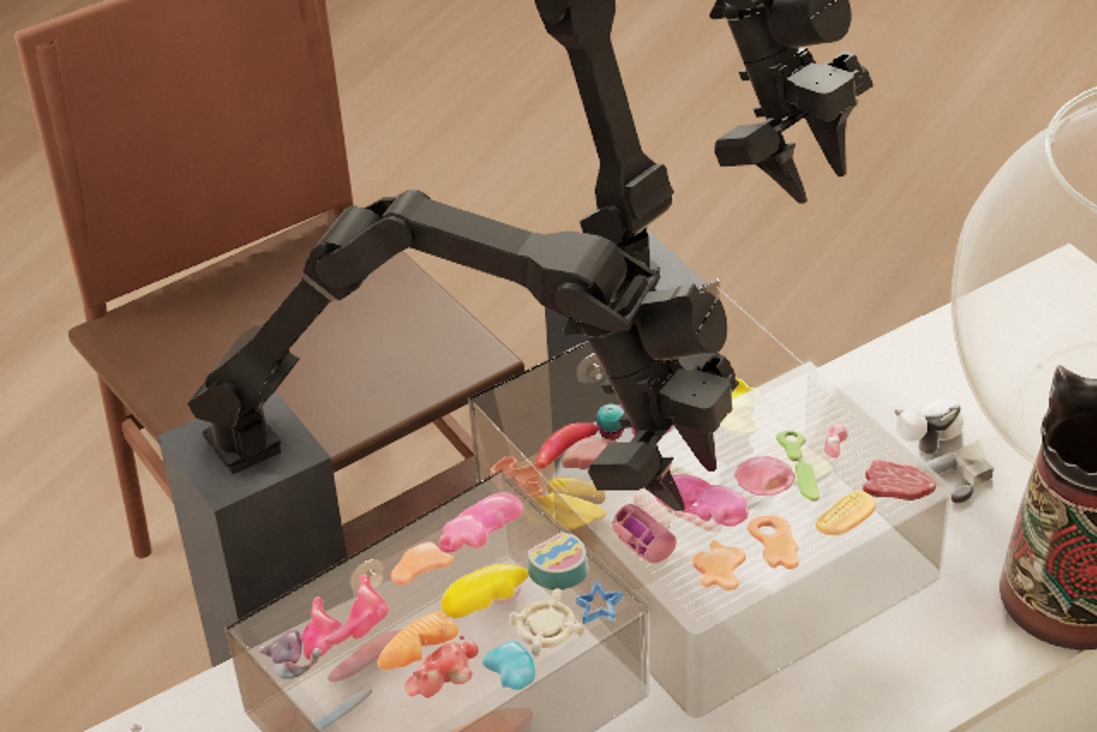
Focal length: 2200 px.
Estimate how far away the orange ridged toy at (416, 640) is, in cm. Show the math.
Real span ≈ 7.8 cm
Edge pixels: (378, 665), (449, 620)
Span in pixels = √((449 − 378)² + (665 − 620)²) = 84 px
Distance from the camera = focal length × real span / span in pixels = 2200 × 7.8 / 84 = 204.3 cm
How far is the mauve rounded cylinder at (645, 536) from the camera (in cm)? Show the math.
Real span ≈ 6.6 cm
Edge pixels: (617, 514), (669, 556)
Span in pixels = √((669 − 617)² + (556 − 514)²) = 67 px
Distance from the camera = focal length × real span / span in pixels = 2200 × 6.6 / 67 = 216.7 cm
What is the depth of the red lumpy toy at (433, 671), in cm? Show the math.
Real span ≈ 7.2 cm
Edge pixels: (404, 684), (477, 653)
Span in pixels = √((477 − 404)² + (684 − 653)²) = 79 px
Distance from the camera = focal length × real span / span in pixels = 2200 × 7.2 / 79 = 200.5 cm
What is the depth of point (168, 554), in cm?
316.1
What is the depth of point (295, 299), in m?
2.172
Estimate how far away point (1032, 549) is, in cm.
212.9
